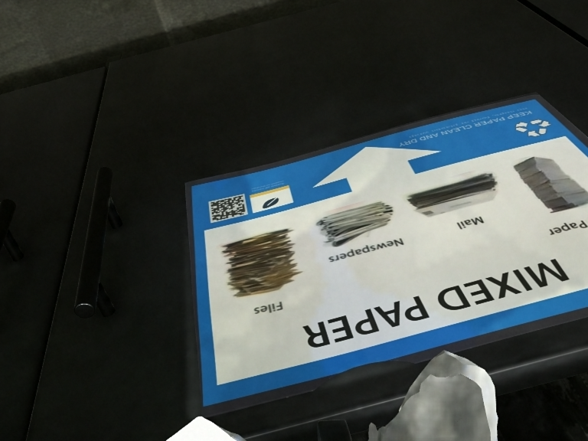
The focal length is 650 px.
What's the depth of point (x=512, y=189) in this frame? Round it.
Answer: About 17 in
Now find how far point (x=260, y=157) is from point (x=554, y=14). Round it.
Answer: About 13 in
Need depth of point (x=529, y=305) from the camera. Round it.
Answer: About 14 in
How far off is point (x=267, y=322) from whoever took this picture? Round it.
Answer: About 15 in
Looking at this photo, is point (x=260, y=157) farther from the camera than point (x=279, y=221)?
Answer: Yes
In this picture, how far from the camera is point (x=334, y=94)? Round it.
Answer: About 23 in
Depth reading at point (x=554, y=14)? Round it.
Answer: About 25 in
